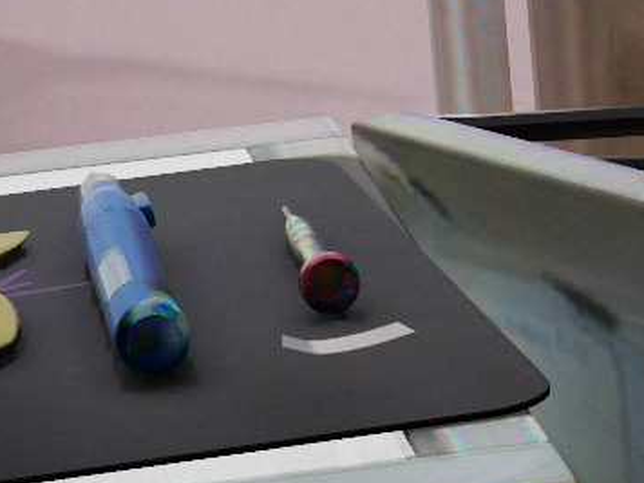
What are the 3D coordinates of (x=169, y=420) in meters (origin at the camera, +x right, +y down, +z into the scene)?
(-0.037, 0.043, 1.046)

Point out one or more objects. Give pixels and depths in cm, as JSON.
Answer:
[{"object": "blue screwdriver", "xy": [129, 270], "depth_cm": 111.1}]

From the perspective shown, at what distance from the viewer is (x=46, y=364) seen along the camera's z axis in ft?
3.630

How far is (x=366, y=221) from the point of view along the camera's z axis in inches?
48.16

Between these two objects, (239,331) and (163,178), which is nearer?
(239,331)

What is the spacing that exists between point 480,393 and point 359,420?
1.29 inches

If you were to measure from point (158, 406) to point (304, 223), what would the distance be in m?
0.146

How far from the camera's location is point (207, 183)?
1.287 m

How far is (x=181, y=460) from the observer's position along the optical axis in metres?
1.018

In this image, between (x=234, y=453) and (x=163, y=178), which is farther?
(x=163, y=178)

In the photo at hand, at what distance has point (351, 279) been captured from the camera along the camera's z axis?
1.123m

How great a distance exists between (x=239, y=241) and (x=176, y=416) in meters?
0.171

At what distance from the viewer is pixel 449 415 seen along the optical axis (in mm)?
1029

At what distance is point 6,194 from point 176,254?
0.107 metres

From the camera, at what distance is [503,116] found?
2467mm

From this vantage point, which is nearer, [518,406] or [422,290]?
[518,406]

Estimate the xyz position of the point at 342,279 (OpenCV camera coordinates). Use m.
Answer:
(0.005, 0.010, 1.123)

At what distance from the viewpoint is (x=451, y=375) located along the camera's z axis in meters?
1.063
